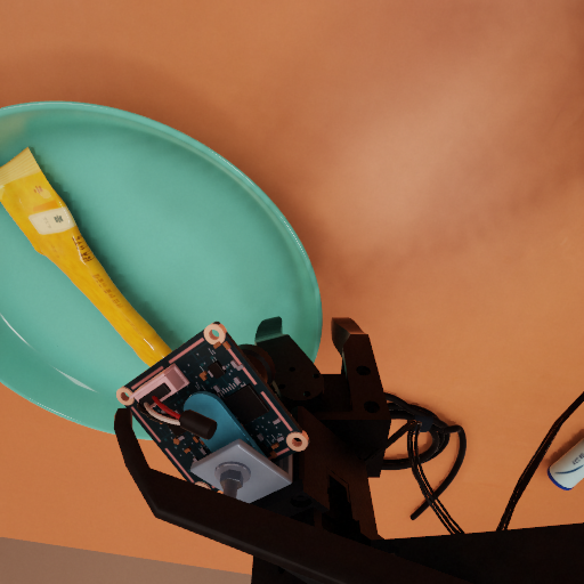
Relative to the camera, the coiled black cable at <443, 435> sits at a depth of 0.28m.
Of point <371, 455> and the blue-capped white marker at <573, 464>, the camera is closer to point <371, 455>.
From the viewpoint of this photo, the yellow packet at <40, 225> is 0.16m away.
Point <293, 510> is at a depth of 0.09m.
